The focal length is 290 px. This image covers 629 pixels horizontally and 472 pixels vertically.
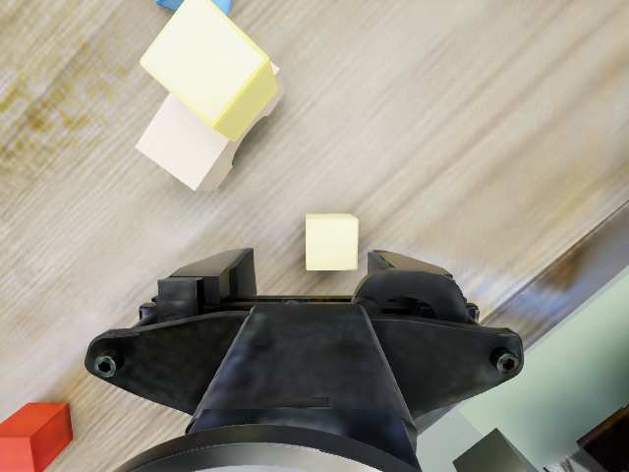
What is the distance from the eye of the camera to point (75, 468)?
0.216 m

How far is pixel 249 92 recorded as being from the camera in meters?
0.095

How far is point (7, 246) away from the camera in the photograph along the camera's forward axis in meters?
0.187

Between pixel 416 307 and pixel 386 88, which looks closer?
pixel 416 307

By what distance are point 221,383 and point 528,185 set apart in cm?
21.6

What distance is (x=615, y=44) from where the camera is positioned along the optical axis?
0.174 m

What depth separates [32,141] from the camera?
0.581 ft

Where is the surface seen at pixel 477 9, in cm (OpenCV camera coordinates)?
(9.5, -13.2, 16.9)

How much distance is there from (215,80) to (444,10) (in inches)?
6.18

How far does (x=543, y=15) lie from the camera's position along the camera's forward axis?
0.171 metres

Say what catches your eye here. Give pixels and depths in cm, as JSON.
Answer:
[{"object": "yellow cube", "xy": [324, 245], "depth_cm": 15.9}]

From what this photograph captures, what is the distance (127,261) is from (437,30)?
9.44 inches

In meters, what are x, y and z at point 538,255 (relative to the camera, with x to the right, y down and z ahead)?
(0.150, 0.013, 0.195)

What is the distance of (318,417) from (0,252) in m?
0.255

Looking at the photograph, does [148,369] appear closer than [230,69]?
Yes

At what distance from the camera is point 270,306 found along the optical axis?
7.0 cm

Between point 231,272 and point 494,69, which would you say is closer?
point 231,272

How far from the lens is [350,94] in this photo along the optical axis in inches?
6.93
